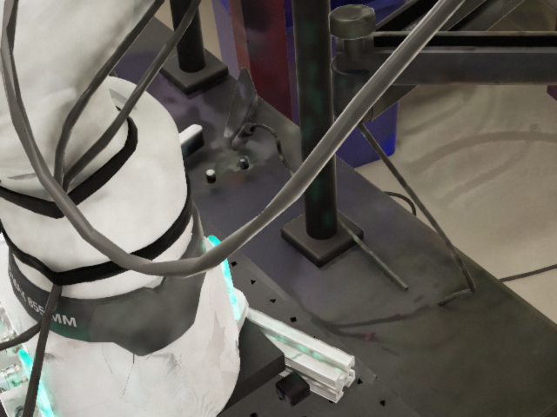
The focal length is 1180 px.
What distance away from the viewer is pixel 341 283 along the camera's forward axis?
3.048 ft

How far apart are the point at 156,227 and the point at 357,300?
0.940 feet

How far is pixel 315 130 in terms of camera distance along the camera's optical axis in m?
0.866

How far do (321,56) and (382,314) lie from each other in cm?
21.1

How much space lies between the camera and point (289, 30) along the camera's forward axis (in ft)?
6.298

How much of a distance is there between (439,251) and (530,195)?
1.253 meters

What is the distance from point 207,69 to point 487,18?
1.310 feet

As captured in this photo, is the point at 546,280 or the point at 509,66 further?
the point at 546,280

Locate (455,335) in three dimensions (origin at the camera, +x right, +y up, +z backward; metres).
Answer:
(0.133, -0.096, -0.884)

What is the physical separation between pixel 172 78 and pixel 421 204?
39.6 centimetres

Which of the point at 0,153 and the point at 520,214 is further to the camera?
the point at 520,214

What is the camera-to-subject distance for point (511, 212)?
212.7cm

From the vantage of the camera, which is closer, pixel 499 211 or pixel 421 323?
pixel 421 323

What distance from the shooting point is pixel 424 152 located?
88.76 inches

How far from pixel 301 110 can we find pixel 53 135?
32.7 centimetres

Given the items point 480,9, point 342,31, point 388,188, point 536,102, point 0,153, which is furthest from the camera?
point 536,102

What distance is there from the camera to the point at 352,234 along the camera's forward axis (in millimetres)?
950

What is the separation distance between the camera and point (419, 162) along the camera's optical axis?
88.04 inches

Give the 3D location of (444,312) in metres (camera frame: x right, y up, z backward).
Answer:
(0.127, -0.079, -0.901)

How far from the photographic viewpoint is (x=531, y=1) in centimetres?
244.9

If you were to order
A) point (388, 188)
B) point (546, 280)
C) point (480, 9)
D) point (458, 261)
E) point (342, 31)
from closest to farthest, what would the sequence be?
point (342, 31) < point (480, 9) < point (458, 261) < point (546, 280) < point (388, 188)

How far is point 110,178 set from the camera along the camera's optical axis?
2.029 ft

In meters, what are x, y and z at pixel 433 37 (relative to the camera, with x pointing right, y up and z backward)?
(0.089, 0.098, -0.676)
